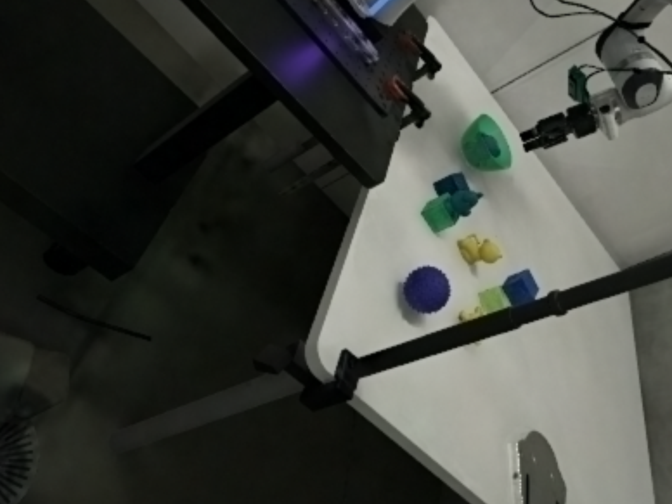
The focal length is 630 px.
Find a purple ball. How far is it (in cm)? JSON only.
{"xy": [421, 283], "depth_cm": 109.0}
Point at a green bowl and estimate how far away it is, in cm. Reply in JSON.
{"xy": [468, 141], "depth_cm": 154.3}
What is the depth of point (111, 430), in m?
1.376
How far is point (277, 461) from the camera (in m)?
1.690
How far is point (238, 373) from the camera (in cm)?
170.0
